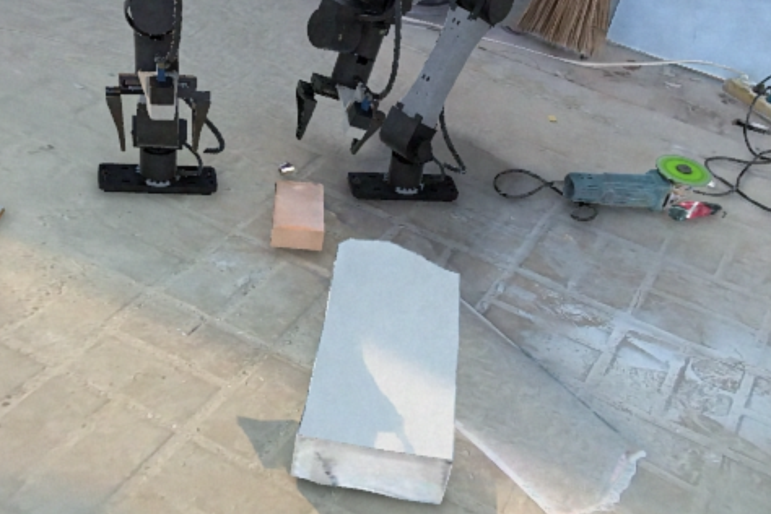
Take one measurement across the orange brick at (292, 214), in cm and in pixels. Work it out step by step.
Actual span ≈ 8.3 cm
Edge pixels: (273, 213), (323, 217)
Span in pixels = √((323 - 273)² + (217 - 213)²) = 50 px
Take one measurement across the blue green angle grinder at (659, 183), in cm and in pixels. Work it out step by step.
Actual span ≈ 27.3 cm
Edge pixels: (572, 201), (710, 174)
Span in pixels = √((710 - 572)² + (201 - 174)²) = 141 px
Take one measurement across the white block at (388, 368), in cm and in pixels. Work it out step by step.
Actual span ≈ 19.4 cm
Edge pixels: (315, 355), (456, 381)
Span in pixels = √((456 - 315)² + (381 - 355)²) = 143 px
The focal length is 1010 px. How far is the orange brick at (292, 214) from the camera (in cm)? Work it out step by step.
Depth = focal length × actual span / span in pixels = 1010 × 8.3 / 50 = 167.7 cm
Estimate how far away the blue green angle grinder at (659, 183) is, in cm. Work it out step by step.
Depth = focal length × actual span / span in pixels = 1010 × 27.3 / 141 = 195.6 cm
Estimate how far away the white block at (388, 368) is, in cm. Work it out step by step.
Depth = focal length × actual span / span in pixels = 1010 × 19.4 / 143 = 137.0 cm
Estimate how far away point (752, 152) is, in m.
2.174
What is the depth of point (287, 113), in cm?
200.3
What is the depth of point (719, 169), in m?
2.105
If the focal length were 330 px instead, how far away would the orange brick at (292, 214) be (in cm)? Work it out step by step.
Depth = focal length × actual span / span in pixels = 330 × 8.3 / 50 = 54.8 cm
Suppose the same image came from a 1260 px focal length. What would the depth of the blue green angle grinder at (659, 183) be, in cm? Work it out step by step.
Depth = focal length × actual span / span in pixels = 1260 × 27.3 / 141 = 244.0 cm
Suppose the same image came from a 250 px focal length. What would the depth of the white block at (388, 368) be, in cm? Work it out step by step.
Depth = focal length × actual span / span in pixels = 250 × 19.4 / 143 = 33.9 cm
